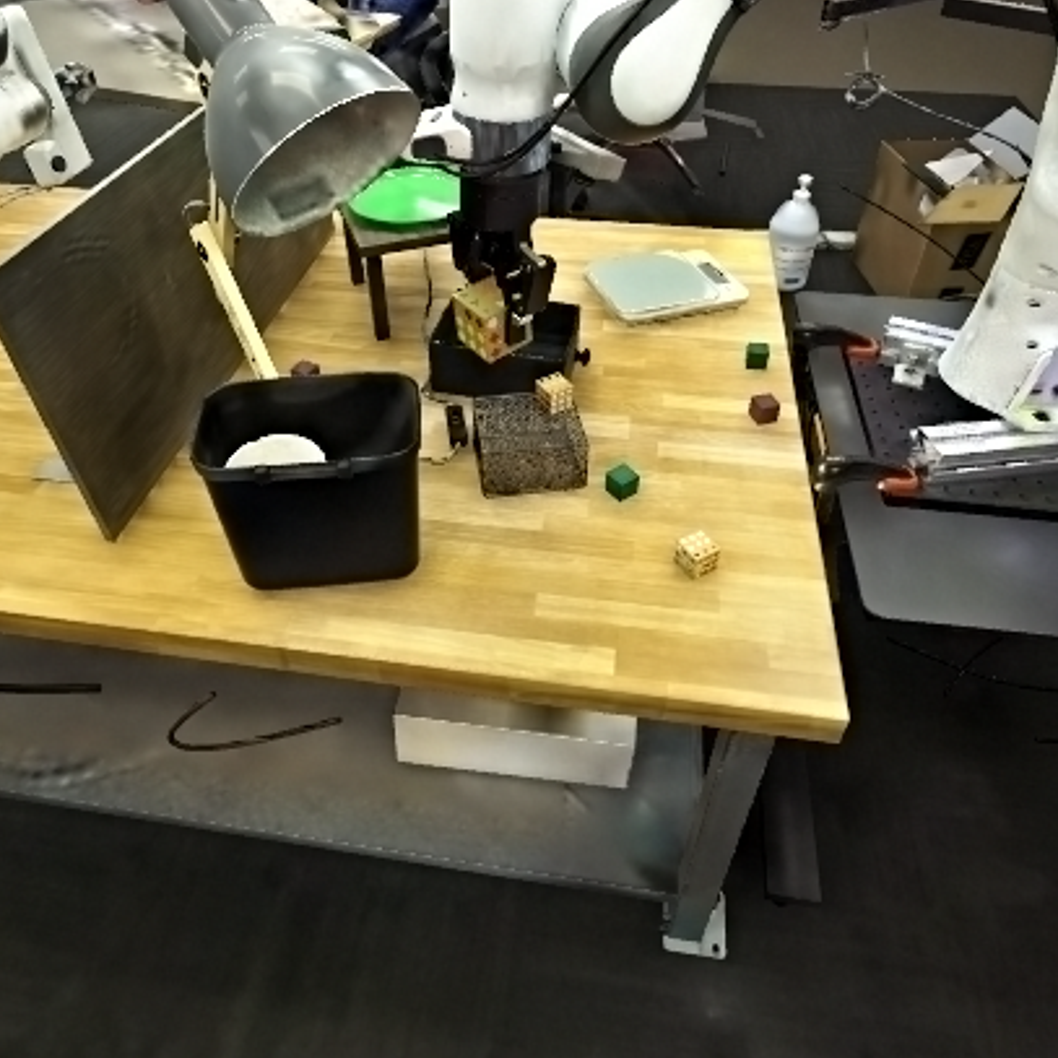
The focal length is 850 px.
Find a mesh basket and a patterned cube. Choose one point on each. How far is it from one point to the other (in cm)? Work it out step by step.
Mesh basket: at (541, 440), depth ≈ 87.5 cm
Patterned cube: at (482, 297), depth ≈ 83.7 cm
Difference in the image plane ≈ 15.3 cm
Depth difference = 87.5 − 83.7 = 3.8 cm
Total distance = √(difference in the image plane² + depth difference²) = √(15.3² + 3.8²) = 15.8 cm
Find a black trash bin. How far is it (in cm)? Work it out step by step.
Location: (334, 541)
Edge pixels: (302, 374), (314, 586)
Size in pixels = √((314 − 302)² + (586 − 374)²) = 212 px
Physical size ≈ 19.7 cm
Distance = focal length × physical size / size in pixels = 850 × 19.7 / 212 = 79.0 cm
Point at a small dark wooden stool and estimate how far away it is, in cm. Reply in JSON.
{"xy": [393, 235], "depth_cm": 105.2}
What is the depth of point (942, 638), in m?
1.639
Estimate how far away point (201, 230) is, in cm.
81.1
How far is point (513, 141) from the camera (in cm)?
70.3
